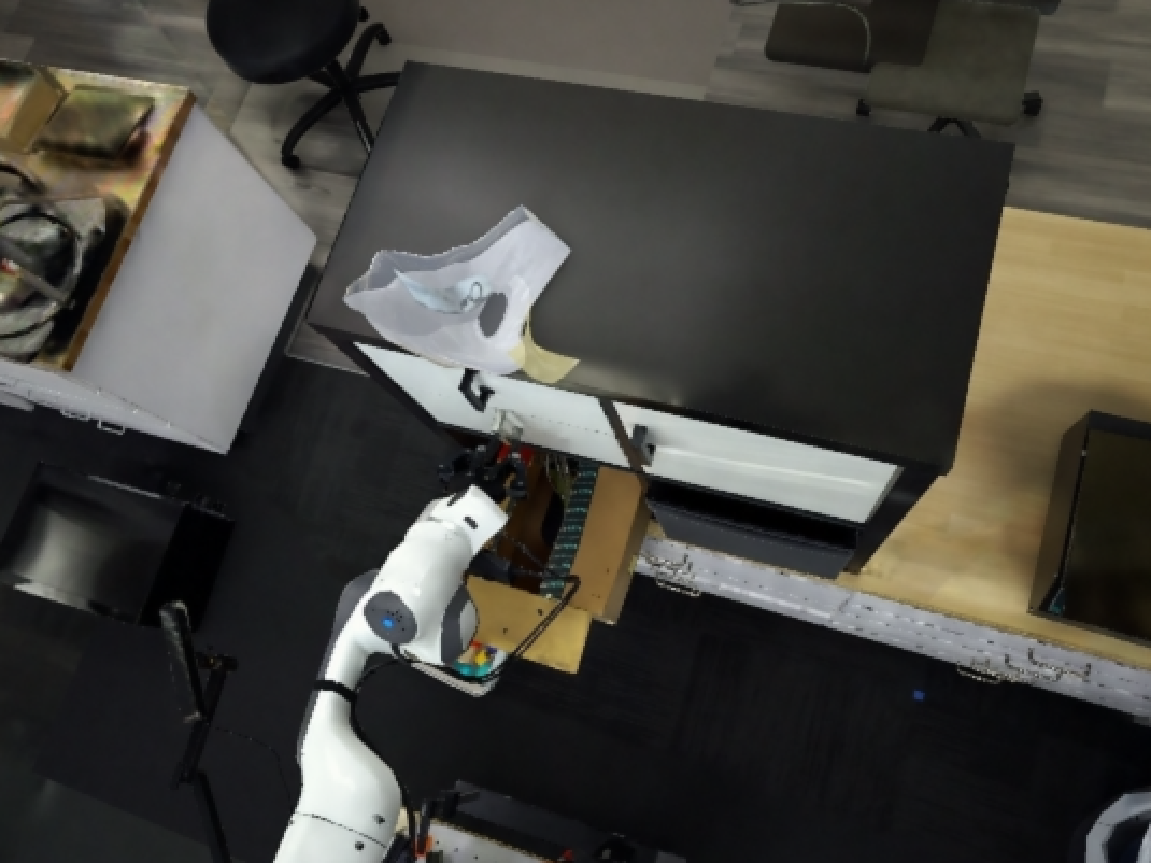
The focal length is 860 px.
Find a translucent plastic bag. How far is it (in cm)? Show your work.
Pixel: (476, 332)
Edges: (353, 307), (539, 293)
Size in the image = √((539 − 353)² + (307 − 293)²) = 187 px
Actual size ≈ 21.3 cm
Distance from the camera = focal length × actual size / size in the image = 860 × 21.3 / 187 = 98.0 cm
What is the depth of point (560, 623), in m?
1.405
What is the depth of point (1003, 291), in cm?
170.4
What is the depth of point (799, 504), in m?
1.230
